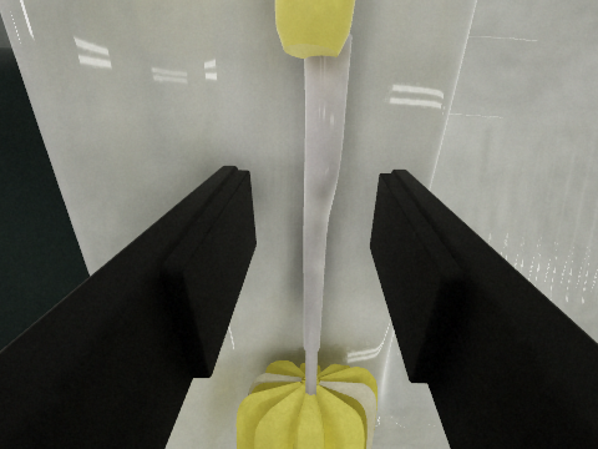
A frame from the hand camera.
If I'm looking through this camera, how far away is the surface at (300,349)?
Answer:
Around 13.7 cm.
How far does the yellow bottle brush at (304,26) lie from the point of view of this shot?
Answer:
Around 4.9 cm.
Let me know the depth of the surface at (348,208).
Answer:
Around 10.5 cm.
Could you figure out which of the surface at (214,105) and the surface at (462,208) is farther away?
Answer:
The surface at (462,208).
